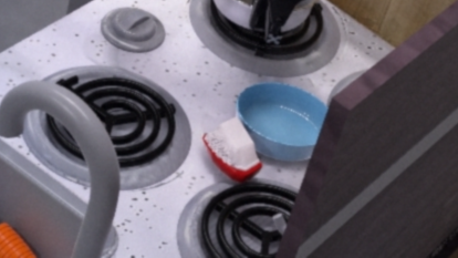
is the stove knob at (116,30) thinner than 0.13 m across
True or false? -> true
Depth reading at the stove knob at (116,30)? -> 1.39 m
